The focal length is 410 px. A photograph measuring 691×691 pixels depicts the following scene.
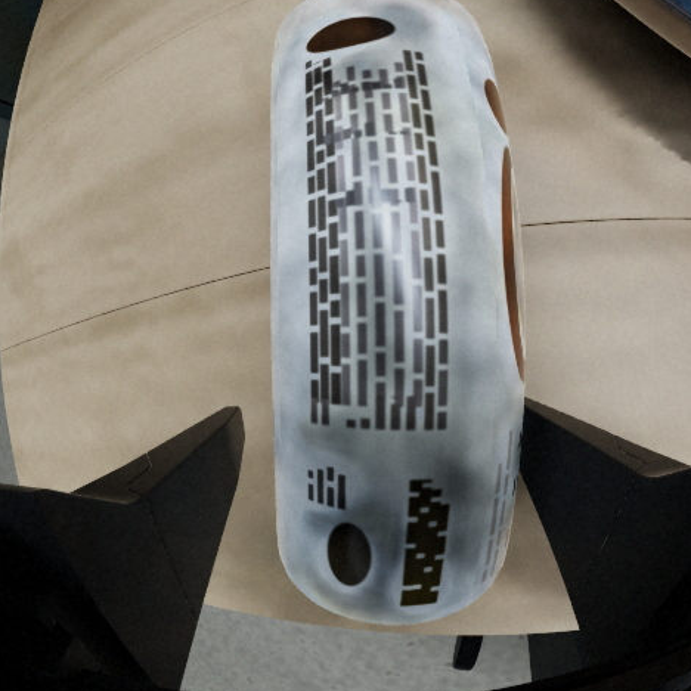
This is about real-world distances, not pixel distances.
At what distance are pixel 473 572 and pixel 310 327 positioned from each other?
0.207 ft

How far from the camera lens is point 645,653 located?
3.4 cm

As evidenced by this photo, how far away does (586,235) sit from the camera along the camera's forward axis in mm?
118

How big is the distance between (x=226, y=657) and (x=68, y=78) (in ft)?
3.326

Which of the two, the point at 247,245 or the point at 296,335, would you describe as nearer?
the point at 296,335

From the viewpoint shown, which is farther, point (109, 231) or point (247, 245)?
point (109, 231)

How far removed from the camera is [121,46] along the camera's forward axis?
18.2 cm

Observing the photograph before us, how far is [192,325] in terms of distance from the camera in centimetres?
16.2

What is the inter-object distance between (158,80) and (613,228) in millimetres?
218

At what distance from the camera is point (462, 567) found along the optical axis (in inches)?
2.97

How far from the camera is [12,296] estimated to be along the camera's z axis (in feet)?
0.687

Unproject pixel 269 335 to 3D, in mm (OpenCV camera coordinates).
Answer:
(-28, -4, 151)

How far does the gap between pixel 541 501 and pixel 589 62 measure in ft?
0.515

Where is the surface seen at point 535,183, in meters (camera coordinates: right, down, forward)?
(0.065, -0.056, 0.123)

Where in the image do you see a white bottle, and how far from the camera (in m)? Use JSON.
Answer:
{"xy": [433, 191], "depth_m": 0.073}

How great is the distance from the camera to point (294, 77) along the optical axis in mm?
83

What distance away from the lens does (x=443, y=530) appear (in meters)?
0.074

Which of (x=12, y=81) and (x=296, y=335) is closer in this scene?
(x=296, y=335)
